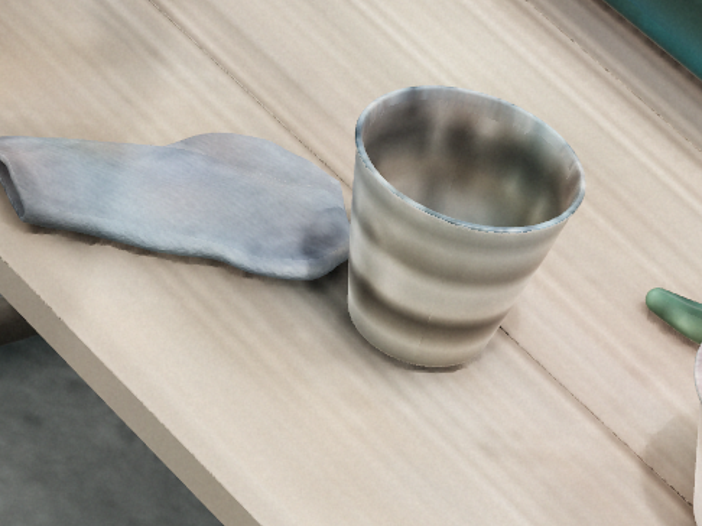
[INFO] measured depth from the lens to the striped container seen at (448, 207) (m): 1.27
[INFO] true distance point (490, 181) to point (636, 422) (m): 0.10
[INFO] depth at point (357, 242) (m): 1.22
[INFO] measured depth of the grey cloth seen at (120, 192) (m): 1.26
